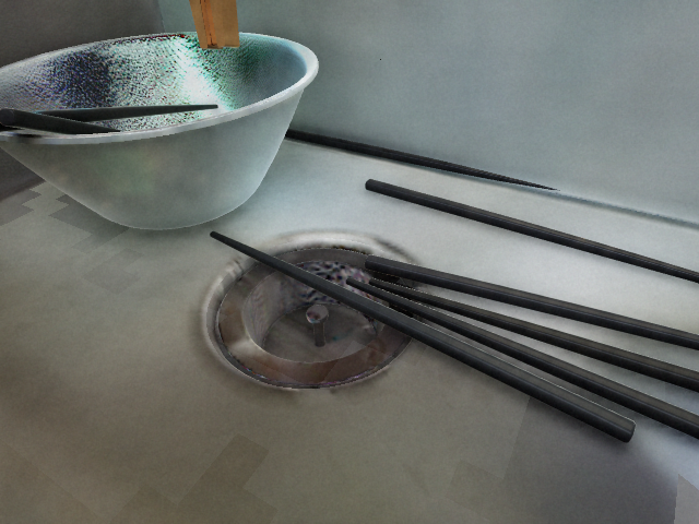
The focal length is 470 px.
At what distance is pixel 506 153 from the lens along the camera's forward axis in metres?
0.33

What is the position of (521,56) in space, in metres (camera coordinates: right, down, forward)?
(0.107, -0.128, 0.290)

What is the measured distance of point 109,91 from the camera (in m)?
0.35

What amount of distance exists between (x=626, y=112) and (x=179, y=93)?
318 mm

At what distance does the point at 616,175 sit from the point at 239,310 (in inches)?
9.79

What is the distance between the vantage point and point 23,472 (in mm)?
175

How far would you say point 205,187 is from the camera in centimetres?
26.2

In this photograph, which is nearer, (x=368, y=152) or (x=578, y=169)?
(x=578, y=169)

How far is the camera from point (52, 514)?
0.531ft

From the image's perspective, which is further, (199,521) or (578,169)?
(578,169)

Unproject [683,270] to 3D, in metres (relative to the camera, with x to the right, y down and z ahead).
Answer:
(0.177, 0.004, 0.247)

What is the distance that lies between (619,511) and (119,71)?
0.40 m

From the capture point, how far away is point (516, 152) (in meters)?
0.32

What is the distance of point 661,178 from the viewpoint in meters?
0.29

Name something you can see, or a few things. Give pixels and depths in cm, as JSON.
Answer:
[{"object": "black chopstick", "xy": [447, 166], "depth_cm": 35.0}]

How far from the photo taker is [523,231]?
0.28m

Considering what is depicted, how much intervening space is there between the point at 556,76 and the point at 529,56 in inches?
0.83

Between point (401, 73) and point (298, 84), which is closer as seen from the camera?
point (298, 84)
